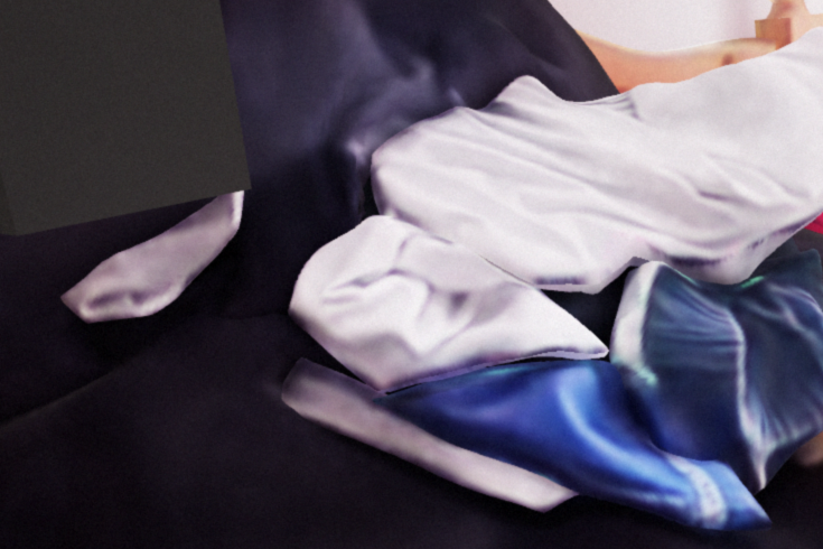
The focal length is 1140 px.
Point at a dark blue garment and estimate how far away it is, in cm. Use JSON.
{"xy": [708, 385], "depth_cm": 35.4}
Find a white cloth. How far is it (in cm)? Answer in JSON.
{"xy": [395, 294], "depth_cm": 32.1}
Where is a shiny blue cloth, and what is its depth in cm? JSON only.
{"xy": [529, 415], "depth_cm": 32.7}
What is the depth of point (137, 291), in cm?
31.9
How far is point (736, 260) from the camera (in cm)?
39.7
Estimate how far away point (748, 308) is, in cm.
39.1
